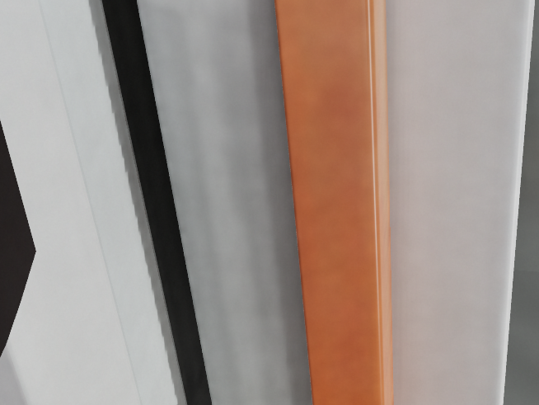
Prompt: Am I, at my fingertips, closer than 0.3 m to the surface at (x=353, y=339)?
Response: Yes.

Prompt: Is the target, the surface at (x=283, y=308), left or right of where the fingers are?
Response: Left.

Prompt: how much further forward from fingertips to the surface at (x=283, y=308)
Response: 12 cm.

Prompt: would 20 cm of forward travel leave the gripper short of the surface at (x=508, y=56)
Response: No.

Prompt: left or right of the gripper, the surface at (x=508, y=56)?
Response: Right.

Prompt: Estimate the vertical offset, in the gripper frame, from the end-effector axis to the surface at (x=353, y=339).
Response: 13 cm down.

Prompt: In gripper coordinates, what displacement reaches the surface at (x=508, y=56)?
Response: 4 cm right / 5 cm down / 12 cm forward.

